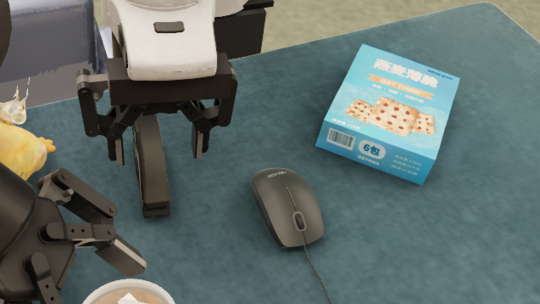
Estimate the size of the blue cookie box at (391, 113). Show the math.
True size: about 13.4 cm
Opposite edges: (336, 94), (443, 132)
Size in pixels = sqrt((443 - 336)^2 + (132 - 94)^2) = 114 px
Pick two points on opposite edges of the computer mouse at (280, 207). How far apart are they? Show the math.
True size: about 6.2 cm
Opposite edges: (260, 216), (314, 195)
Size in pixels = sqrt((314 - 260)^2 + (216 - 195)^2) = 58 px
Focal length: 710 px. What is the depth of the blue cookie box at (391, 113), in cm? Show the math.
Distance = focal length * true size / size in pixels = 710 * 13.4 / 114 = 83.5 cm
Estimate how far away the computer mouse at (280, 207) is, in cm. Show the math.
Distance = focal length * true size / size in pixels = 710 * 6.2 / 58 = 75.9 cm
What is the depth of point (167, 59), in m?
0.505
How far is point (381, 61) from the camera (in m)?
0.907
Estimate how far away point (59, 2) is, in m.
0.922
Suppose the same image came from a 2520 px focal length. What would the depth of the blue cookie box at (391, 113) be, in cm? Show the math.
Distance = focal length * true size / size in pixels = 2520 * 13.4 / 114 = 296.2 cm
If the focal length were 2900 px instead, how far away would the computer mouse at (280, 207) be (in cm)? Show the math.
Distance = focal length * true size / size in pixels = 2900 * 6.2 / 58 = 310.0 cm
